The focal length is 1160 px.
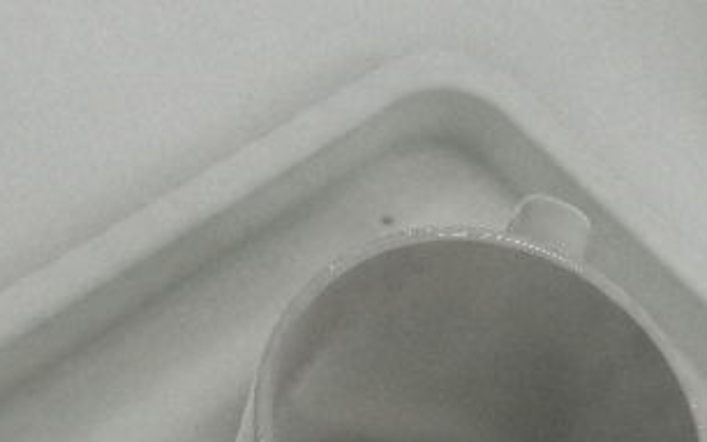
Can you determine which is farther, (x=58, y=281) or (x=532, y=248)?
(x=58, y=281)

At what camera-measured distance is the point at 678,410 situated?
20.4 cm

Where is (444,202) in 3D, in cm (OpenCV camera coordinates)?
(2.7, -0.5, 34.1)

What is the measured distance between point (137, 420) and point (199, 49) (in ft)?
0.422

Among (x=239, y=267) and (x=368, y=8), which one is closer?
(x=239, y=267)

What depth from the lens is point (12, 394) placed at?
0.275m

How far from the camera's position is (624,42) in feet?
1.321

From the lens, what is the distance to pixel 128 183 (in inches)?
12.91

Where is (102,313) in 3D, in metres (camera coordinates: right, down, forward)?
(-0.061, 0.023, 0.283)

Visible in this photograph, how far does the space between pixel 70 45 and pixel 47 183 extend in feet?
0.169

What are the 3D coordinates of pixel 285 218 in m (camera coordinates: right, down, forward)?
(-0.019, 0.000, 0.320)

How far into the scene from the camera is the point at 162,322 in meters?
0.298

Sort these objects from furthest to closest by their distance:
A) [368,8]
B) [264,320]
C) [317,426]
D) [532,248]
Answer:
[368,8]
[264,320]
[317,426]
[532,248]

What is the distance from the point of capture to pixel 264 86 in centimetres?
35.8

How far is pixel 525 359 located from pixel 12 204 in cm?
15.3

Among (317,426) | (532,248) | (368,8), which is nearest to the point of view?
(532,248)

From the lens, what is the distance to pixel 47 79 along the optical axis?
344mm

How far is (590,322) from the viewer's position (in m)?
0.219

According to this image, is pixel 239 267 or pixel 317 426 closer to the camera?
pixel 317 426

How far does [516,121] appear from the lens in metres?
0.332

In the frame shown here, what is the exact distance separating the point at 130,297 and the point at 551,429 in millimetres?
110

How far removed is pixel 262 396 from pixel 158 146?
166 millimetres
